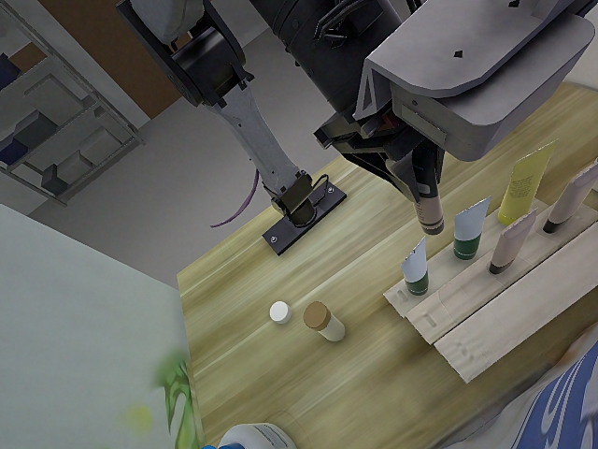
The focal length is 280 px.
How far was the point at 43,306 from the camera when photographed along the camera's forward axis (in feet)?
1.33

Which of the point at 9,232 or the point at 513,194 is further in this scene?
the point at 9,232

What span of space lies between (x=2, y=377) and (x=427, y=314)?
0.52 metres

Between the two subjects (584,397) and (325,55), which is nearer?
(584,397)

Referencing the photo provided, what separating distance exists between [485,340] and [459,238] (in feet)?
0.46

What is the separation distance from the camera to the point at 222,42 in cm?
35.3

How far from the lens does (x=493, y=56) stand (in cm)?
7.7

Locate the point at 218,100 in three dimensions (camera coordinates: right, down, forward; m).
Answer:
(-0.108, -0.165, 0.377)

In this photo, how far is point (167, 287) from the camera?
71.4 cm

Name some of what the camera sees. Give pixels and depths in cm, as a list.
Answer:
- yellow tube [532,167]: 36.0 cm
- beige cosmetic tube [567,206]: 33.5 cm
- beige cream tube [504,249]: 32.6 cm

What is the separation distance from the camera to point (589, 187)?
31.9 centimetres

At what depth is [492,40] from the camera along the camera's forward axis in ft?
0.26

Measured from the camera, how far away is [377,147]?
0.481ft

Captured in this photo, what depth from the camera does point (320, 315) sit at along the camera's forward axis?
41.6 cm

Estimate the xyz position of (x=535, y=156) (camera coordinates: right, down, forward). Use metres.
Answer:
(0.294, -0.084, 0.350)

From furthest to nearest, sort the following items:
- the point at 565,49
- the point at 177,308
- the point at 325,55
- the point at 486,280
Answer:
the point at 177,308 > the point at 486,280 > the point at 325,55 > the point at 565,49

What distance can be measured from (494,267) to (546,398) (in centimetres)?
16.4

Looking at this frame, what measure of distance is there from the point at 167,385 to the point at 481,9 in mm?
649
